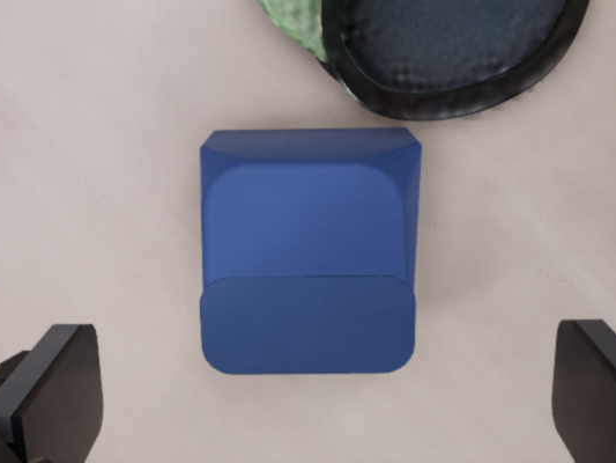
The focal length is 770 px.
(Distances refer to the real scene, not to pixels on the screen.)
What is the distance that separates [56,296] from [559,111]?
18.3 cm

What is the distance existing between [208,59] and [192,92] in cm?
1.2

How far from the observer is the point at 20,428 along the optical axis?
107 millimetres

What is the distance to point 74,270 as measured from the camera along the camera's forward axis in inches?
10.57

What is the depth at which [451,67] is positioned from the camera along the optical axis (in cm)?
24.4

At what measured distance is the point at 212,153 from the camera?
0.716 feet

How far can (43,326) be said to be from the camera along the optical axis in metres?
0.274

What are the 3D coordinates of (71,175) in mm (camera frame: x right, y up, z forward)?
(-80, 19, 259)

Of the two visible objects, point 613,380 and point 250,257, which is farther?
point 250,257

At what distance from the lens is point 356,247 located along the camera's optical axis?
213 mm

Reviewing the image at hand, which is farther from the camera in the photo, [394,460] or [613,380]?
[394,460]

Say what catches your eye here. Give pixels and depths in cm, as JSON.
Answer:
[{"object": "blue block", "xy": [342, 200], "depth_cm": 21.0}]

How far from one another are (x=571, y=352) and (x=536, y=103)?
0.137 m

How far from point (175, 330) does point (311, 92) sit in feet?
0.318

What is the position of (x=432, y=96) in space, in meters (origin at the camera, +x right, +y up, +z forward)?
(0.039, 0.042, 0.243)

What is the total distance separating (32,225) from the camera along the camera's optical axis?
0.264 metres

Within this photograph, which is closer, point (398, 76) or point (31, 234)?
point (398, 76)

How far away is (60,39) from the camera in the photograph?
24.7 centimetres
